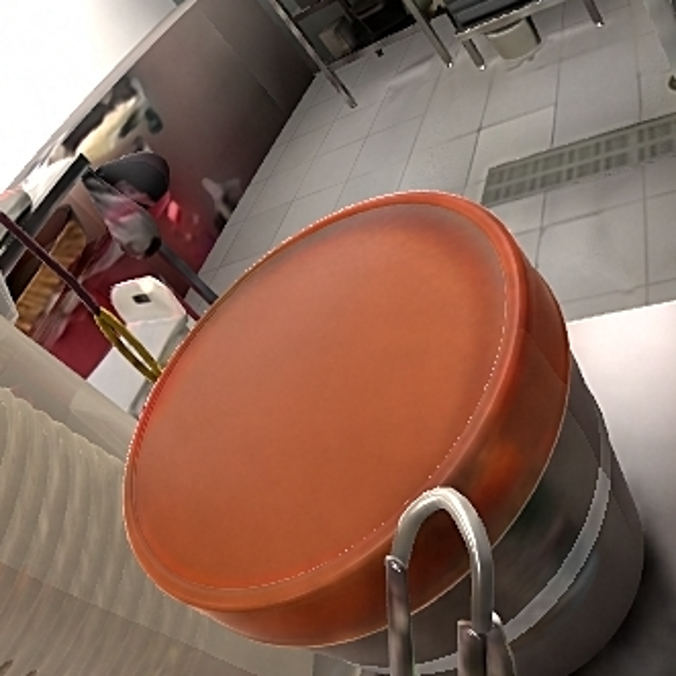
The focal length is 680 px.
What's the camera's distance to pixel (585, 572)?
18.8cm
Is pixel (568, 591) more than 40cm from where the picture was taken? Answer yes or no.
No
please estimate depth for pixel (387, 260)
19.8cm
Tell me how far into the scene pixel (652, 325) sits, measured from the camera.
31.2cm
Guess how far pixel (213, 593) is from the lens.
15.3cm
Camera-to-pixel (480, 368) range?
14.8cm
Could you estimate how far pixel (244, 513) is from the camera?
16.6cm
